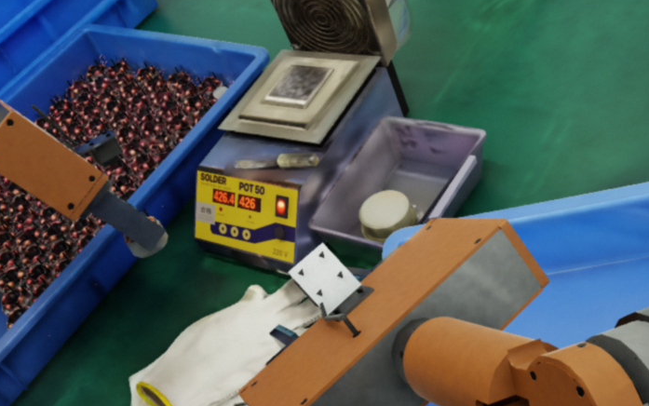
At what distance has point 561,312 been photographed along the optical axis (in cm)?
67.3

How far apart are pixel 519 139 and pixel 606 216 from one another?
0.205m

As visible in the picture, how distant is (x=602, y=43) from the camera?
0.902 meters

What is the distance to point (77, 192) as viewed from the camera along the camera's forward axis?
0.624m

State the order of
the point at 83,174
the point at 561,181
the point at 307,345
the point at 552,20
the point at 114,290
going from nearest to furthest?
the point at 307,345, the point at 83,174, the point at 561,181, the point at 114,290, the point at 552,20

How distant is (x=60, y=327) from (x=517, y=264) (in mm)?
588

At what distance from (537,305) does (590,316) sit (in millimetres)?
46

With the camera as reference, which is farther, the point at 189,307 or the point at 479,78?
the point at 479,78

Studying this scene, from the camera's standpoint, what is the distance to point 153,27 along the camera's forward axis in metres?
1.297

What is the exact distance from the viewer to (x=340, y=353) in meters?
0.396

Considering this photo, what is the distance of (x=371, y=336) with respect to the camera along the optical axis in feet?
1.274

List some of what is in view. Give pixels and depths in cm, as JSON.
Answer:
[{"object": "soldering station", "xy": [235, 207], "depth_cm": 81.9}]

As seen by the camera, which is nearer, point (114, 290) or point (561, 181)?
point (561, 181)

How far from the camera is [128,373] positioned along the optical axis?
79.9 centimetres

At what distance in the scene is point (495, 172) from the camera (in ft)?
2.686

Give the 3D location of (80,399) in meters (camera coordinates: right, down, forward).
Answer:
(-0.242, 0.196, 0.797)

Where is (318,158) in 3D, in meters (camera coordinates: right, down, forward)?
(-0.005, -0.044, 0.788)

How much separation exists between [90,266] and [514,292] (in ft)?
1.868
